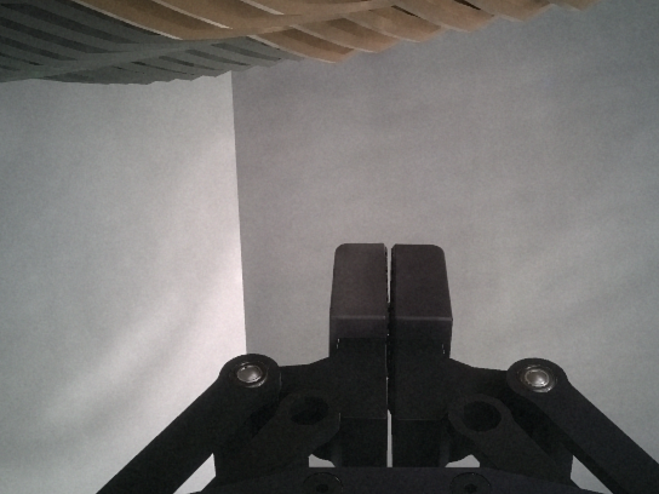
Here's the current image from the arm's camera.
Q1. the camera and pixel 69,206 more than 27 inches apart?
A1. no

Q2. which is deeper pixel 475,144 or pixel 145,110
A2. pixel 475,144

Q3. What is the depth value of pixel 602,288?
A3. 17.8 inches

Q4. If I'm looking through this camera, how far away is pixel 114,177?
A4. 14.7 inches

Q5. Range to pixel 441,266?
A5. 5.8 inches

